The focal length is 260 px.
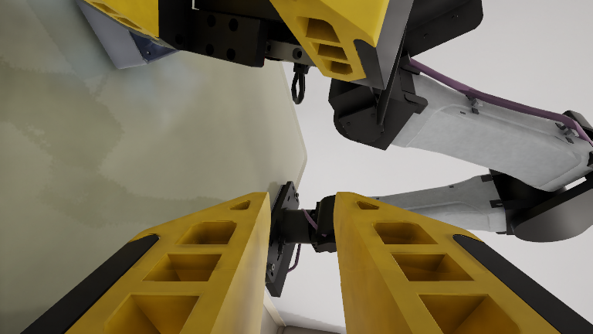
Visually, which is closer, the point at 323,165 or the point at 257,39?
the point at 257,39

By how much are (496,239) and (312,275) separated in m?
0.979

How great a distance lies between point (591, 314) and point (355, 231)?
6.385 feet

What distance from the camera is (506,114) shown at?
0.244 metres

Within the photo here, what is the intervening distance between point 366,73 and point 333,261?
1.500 metres

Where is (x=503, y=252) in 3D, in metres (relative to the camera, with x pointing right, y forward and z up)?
(0.896, 1.124, -0.370)

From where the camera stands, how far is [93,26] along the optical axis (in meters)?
0.202

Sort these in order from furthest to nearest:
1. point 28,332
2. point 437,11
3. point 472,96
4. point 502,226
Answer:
point 502,226 > point 472,96 > point 437,11 > point 28,332

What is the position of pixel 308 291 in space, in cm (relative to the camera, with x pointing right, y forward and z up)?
(8.1, 175.0, -84.3)

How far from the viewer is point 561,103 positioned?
0.730 meters

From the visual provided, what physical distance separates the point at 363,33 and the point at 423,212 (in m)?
0.339

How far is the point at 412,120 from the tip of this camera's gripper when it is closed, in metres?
0.184

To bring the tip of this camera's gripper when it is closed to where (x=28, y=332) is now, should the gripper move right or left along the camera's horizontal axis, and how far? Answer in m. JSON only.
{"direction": "left", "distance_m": 0.037}

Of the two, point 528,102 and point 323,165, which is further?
point 323,165

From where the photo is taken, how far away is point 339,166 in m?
1.045

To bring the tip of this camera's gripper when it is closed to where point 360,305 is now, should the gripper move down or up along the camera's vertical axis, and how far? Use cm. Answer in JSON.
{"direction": "down", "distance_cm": 1.8}

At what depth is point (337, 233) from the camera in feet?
0.274

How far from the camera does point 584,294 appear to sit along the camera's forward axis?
45.82 inches

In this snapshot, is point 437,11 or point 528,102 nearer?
point 437,11

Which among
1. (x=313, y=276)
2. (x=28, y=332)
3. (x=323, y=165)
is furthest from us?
(x=313, y=276)

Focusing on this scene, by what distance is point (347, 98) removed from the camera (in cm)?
21.4

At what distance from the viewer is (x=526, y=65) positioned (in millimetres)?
694

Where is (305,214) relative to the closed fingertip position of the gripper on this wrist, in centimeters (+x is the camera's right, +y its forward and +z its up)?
(1.4, 37.4, -7.2)

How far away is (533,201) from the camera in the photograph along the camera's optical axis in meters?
0.287

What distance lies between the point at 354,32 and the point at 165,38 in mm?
125

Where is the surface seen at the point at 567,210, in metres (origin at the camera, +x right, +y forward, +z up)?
(0.273, 0.261, -0.044)

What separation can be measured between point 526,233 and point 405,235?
1.122 ft
